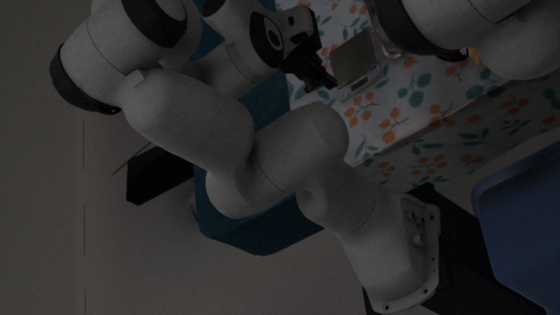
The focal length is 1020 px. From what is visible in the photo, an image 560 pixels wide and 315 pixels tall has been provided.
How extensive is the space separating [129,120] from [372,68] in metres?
0.74

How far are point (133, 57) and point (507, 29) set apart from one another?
0.52 m

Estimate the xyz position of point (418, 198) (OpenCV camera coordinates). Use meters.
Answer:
(0.246, 0.072, 1.804)

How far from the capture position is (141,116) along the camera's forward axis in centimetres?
137.0

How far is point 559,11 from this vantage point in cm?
109.8

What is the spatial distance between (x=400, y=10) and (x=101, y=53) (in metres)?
0.48

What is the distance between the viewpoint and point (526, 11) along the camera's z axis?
107.9 cm

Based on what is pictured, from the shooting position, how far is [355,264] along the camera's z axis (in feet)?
5.70

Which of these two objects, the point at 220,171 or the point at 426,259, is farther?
the point at 426,259

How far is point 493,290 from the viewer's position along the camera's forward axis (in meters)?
1.90

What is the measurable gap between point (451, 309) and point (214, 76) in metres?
0.65

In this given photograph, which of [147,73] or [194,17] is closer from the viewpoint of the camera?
[147,73]

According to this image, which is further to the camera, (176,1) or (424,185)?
(424,185)

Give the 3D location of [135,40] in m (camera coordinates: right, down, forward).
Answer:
(-0.192, -0.155, 1.352)

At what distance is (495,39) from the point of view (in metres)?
1.09

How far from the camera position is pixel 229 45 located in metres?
1.74

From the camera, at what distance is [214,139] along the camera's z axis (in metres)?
1.42
